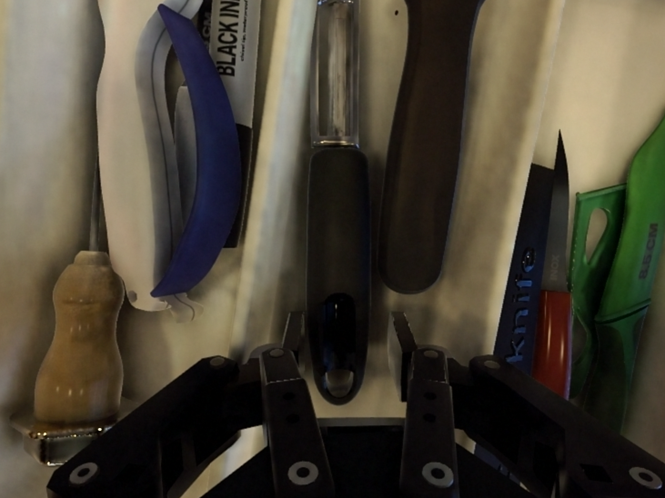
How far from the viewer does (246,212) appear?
182mm

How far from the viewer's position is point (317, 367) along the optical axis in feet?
0.569

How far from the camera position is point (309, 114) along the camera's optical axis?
17.8 cm

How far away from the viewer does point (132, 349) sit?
0.189 metres

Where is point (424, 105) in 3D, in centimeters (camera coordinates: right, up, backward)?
(3.4, 5.3, -14.6)

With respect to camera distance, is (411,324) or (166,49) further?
(411,324)

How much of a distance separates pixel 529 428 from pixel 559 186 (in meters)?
0.118

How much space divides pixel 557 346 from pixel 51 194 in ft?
0.752

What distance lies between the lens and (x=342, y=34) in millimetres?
170

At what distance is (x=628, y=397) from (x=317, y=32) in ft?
0.709

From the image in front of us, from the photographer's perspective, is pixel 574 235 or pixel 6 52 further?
pixel 574 235

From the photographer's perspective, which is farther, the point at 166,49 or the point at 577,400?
the point at 577,400

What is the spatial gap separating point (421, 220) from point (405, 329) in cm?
4.5

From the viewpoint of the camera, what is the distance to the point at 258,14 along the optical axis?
0.538 feet

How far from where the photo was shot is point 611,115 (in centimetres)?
18.2

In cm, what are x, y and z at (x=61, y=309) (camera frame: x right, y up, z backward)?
(-10.8, -2.4, -15.7)

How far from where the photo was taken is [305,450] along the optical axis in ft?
0.287

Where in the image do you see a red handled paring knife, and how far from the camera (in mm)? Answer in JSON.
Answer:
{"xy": [556, 296], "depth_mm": 183}
